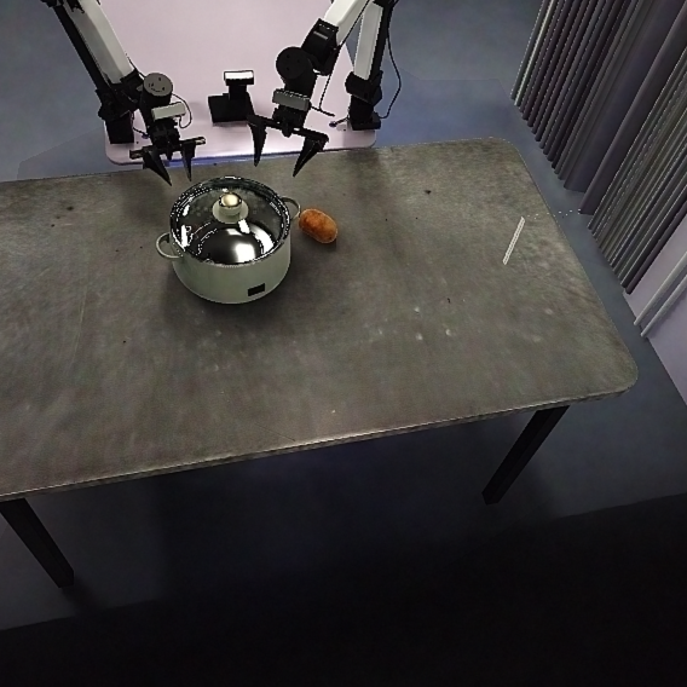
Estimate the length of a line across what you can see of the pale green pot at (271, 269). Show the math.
Physical size ≈ 23.4 cm
Opposite edges: (172, 266), (288, 266)
Apparent size = 288 - 172 = 116 px
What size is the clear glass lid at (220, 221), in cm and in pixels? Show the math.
Physical size ≈ 23.7 cm
Opposite edges: (169, 221), (290, 221)
Apparent size = 290 - 169 = 121 px
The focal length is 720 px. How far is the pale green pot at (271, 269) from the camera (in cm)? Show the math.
Depth = focal length · physical size / apparent size = 720 · 23.4 / 116 = 145.2 cm
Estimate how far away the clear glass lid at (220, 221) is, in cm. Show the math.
Depth = focal length · physical size / apparent size = 720 · 23.7 / 121 = 141.0 cm
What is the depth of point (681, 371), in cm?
232.6
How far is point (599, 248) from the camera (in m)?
2.695
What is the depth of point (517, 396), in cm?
140.2
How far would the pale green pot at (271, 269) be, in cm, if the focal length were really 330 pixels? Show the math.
Depth = focal length · physical size / apparent size = 330 · 23.4 / 116 = 66.6 cm
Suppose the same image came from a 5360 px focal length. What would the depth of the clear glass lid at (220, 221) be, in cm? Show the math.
Depth = focal length · physical size / apparent size = 5360 · 23.7 / 121 = 1049.9 cm
